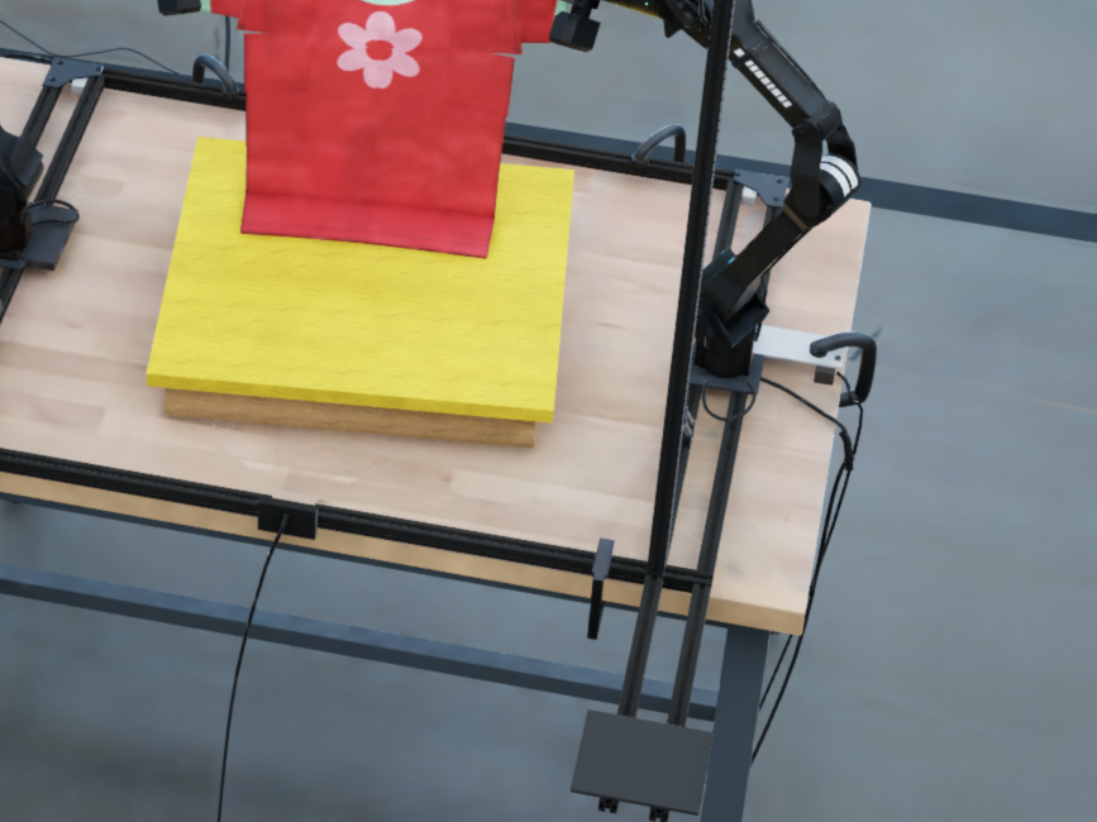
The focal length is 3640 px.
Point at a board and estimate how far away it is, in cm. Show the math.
Location: (228, 311)
Edge pixels: (167, 274), (562, 309)
Size in pixels = sqrt((562 - 167)^2 + (309 - 274)^2) = 397 px
Actual size: about 48.5 cm
Depth = focal length * actual size / size in pixels = 3640 * 48.5 / 397 = 444.7 cm
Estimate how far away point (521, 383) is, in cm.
432.3
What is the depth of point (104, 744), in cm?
495.3
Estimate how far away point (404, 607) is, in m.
5.180
